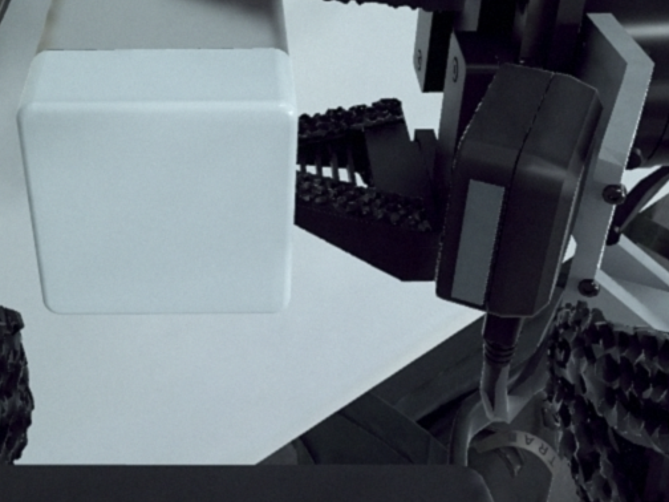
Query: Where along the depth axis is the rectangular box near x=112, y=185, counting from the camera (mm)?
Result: Approximately 219 mm.
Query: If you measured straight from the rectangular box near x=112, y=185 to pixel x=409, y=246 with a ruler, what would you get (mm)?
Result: 96 mm
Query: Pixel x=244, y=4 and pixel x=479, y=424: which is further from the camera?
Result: Pixel x=479, y=424 sits farther back.
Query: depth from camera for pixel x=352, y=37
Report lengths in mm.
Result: The depth is 510 mm.
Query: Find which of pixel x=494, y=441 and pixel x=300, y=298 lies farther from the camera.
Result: My answer is pixel x=494, y=441.
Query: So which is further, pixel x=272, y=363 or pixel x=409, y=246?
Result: Pixel x=272, y=363.
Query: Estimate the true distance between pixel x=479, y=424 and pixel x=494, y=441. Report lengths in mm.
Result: My estimate is 138 mm.
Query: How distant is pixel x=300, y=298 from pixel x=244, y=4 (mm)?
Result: About 345 mm.
